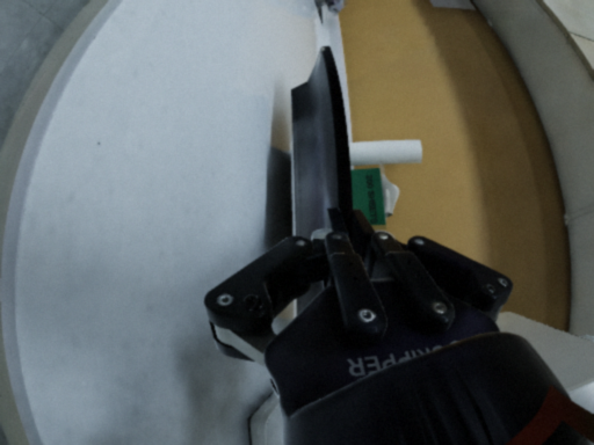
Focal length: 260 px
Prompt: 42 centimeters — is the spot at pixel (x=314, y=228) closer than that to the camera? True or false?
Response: true

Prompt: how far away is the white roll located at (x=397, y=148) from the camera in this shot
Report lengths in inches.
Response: Approximately 20.8 inches.

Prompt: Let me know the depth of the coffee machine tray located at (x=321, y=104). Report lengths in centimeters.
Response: Close to 19.8 centimeters.

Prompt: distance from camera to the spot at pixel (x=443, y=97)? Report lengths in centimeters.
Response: Roughly 62.4 centimeters from the viewpoint.

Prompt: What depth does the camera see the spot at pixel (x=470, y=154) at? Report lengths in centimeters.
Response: The spot at pixel (x=470, y=154) sits about 57.4 centimeters away.

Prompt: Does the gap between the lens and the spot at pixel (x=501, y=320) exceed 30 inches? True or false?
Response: false

